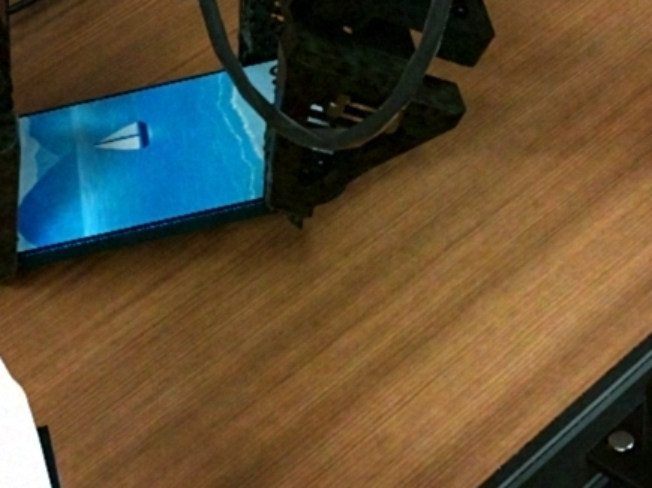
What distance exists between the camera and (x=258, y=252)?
0.740 metres

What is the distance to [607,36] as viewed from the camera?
32.32 inches

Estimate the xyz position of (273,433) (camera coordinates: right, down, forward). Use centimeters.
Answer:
(-1.8, 6.4, 67.3)

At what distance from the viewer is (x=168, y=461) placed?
667mm

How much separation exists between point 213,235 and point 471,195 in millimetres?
99

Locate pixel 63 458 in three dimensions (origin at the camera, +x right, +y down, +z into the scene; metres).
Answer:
(-0.089, 0.073, 0.671)

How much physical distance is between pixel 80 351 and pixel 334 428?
0.331 feet

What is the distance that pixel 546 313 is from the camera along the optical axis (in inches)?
27.77

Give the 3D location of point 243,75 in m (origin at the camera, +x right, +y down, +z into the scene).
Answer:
(-0.026, -0.052, 0.615)

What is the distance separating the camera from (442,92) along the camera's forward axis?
2.248ft

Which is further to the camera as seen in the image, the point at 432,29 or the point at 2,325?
the point at 2,325

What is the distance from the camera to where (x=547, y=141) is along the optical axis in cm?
77.5

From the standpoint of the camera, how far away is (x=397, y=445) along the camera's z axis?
665 mm

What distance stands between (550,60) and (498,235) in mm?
108

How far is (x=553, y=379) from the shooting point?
682mm

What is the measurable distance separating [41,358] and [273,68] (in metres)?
0.151

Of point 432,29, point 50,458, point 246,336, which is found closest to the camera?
point 50,458

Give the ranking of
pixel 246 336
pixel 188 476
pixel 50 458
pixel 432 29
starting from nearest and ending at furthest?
pixel 50 458 < pixel 432 29 < pixel 188 476 < pixel 246 336

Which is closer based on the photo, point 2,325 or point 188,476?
point 188,476

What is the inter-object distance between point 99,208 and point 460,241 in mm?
135

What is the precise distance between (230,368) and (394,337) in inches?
2.34

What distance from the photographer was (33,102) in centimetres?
81.8

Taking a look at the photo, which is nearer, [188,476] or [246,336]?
[188,476]
